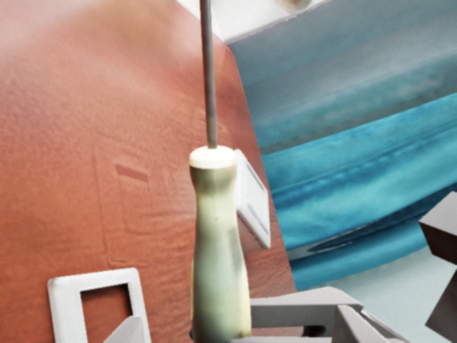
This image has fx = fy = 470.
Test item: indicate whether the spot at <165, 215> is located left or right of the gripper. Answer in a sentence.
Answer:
That's left.
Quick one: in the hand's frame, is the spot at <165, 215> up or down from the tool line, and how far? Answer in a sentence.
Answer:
For the arm to point straight at the spot at <165, 215>, its up/down shift in the gripper frame is 14.1 cm down.
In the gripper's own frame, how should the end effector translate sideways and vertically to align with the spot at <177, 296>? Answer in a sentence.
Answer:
Move 4.8 cm to the left and 19.0 cm down.
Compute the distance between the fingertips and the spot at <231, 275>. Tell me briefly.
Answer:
roughly 4.2 cm
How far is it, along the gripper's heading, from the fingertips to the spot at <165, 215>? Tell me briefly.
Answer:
27.7 cm forward.
